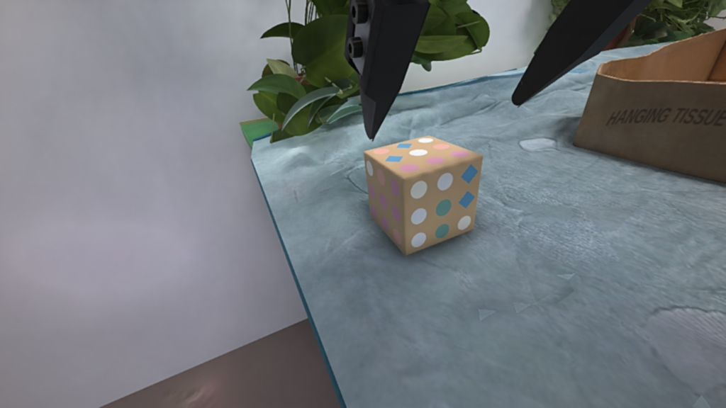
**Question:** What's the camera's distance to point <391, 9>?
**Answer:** 6.1 cm.

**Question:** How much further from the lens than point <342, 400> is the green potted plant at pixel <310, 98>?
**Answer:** 14.1 cm.

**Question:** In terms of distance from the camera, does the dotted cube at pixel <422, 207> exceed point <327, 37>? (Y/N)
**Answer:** N.

